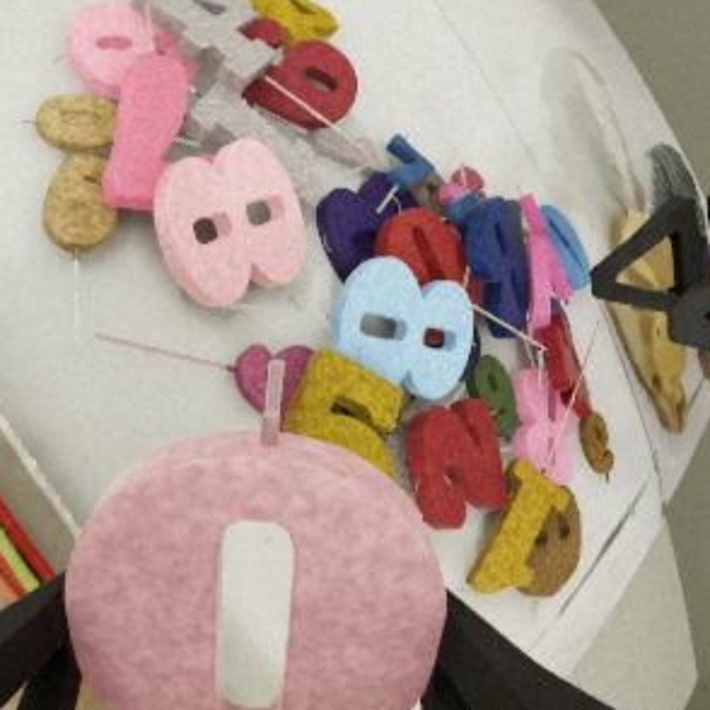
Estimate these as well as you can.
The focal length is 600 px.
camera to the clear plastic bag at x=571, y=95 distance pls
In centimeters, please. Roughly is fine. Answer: It's 59cm away.
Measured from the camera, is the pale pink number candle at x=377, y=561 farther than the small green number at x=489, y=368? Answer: No
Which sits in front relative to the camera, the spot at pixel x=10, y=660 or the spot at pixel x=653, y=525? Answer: The spot at pixel x=10, y=660, I think.
